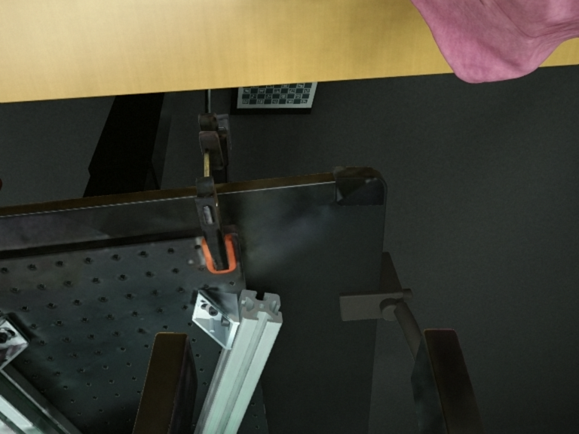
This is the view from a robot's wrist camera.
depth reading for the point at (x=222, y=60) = 0.491 meters.
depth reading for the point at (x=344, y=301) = 0.569 meters.
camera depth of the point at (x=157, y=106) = 0.799 meters.
